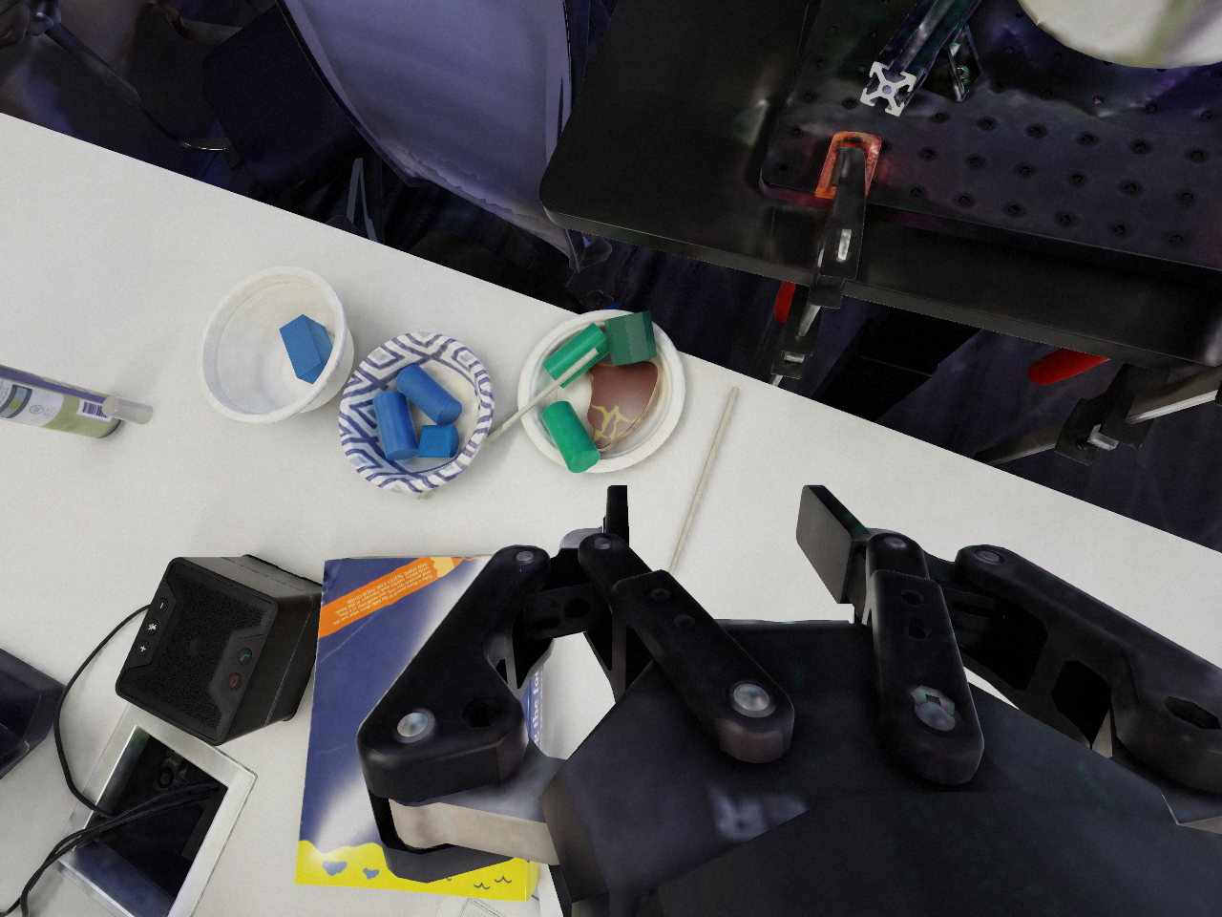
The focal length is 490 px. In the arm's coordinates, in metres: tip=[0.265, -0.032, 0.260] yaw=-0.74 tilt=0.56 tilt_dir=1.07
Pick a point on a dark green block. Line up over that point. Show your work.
Dark green block: pixel (631, 349)
Going straight down, the gripper lands at: (700, 534)
Offset right in the image ~ -0.053 m
Offset up in the image ~ 0.153 m
Image right, in the arm's axes = (cos(yaw), sin(yaw)) = (cos(-0.74), sin(-0.74)) = (0.738, -0.674)
Image up, in the arm's axes = (-sin(yaw), cos(yaw)) = (0.674, 0.738)
Move = offset right * image right + offset up * image up = -0.053 * (0.738, -0.674) + 0.153 * (0.674, 0.738) = (0.064, 0.149) m
Goal = tip + move = (0.265, -0.032) + (0.064, 0.149) = (0.329, 0.117) m
Distance to move = sqrt(0.064**2 + 0.149**2) = 0.162 m
Lined up before the move (within 0.02 m)? 0.162 >= 0.02, so no
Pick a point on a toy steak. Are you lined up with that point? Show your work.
Toy steak: pixel (617, 419)
Going straight down, the gripper lands at: (700, 534)
Offset right in the image ~ -0.070 m
Offset up in the image ~ 0.099 m
Image right, in the arm's axes = (cos(yaw), sin(yaw)) = (cos(-0.74), sin(-0.74)) = (0.738, -0.674)
Image up, in the arm's axes = (-sin(yaw), cos(yaw)) = (0.674, 0.738)
Move = offset right * image right + offset up * image up = -0.070 * (0.738, -0.674) + 0.099 * (0.674, 0.738) = (0.015, 0.120) m
Goal = tip + move = (0.265, -0.032) + (0.015, 0.120) = (0.280, 0.088) m
Distance to move = sqrt(0.015**2 + 0.120**2) = 0.121 m
Lined up (within 0.02 m)? 0.121 >= 0.02, so no
